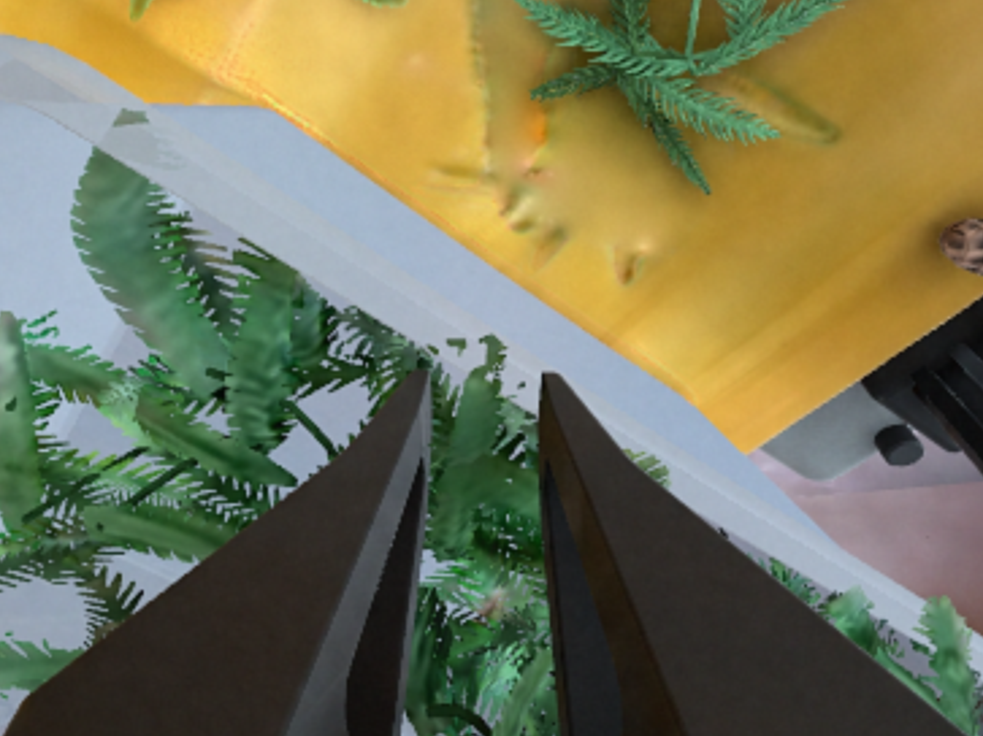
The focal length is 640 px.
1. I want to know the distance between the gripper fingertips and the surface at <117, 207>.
7.7 centimeters.
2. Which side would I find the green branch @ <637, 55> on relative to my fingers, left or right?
Right.
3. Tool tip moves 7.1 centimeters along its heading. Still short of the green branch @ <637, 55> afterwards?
Yes.
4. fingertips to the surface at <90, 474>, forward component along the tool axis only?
1.5 centimeters.
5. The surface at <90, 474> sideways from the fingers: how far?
Left 9.5 centimeters.
